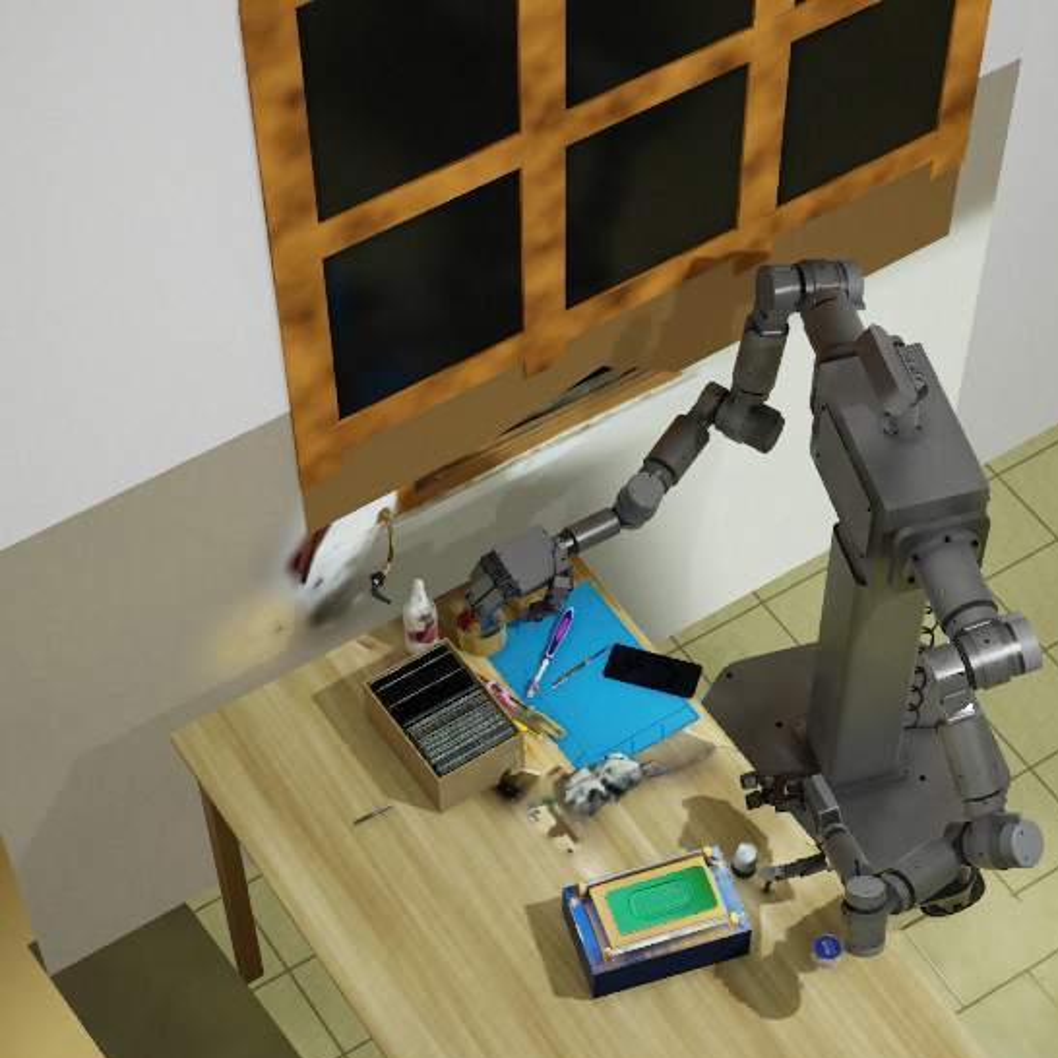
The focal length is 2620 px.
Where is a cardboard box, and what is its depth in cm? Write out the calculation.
Pixel: (466, 777)
Edges: (398, 759), (489, 690)
Span in the image = √((489 − 398)² + (759 − 690)²) = 114 px
Actual span ≈ 19.2 cm
Distance from the camera = focal length × actual span ÷ span in the image = 2620 × 19.2 ÷ 114 = 441.3 cm
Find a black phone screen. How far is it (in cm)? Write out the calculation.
Pixel: (650, 667)
Edges: (608, 659), (697, 682)
Span in the image = √((697 − 608)² + (682 − 659)²) = 92 px
Actual span ≈ 15.9 cm
Distance from the camera = focal length × actual span ÷ span in the image = 2620 × 15.9 ÷ 92 = 452.8 cm
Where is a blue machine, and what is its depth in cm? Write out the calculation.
Pixel: (591, 923)
Edges: (573, 944), (738, 897)
Span in the image = √((738 − 573)² + (944 − 897)²) = 172 px
Actual span ≈ 27.2 cm
Distance from the camera = focal length × actual span ÷ span in the image = 2620 × 27.2 ÷ 172 = 414.3 cm
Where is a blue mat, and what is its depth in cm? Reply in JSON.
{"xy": [607, 717], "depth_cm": 446.6}
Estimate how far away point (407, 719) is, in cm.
434.0
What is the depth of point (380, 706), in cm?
435.0
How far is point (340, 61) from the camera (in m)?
3.768
